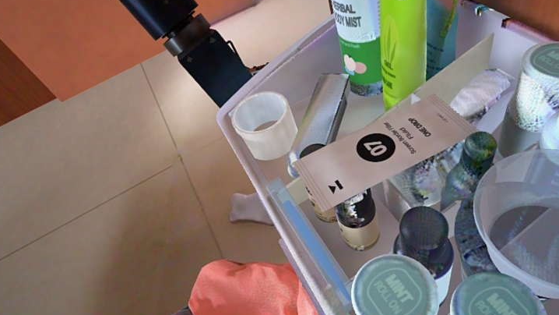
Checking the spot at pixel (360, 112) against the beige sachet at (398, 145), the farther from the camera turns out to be the spot at pixel (360, 112).
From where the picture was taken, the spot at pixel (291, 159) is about 0.271m away.
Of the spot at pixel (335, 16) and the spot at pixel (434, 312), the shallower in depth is the spot at pixel (434, 312).
